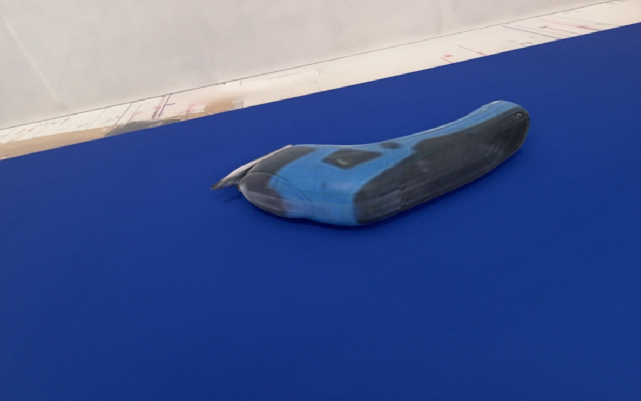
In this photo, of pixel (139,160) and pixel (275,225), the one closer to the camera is pixel (275,225).
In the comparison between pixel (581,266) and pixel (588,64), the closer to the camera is pixel (581,266).
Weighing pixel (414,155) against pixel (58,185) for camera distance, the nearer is pixel (414,155).
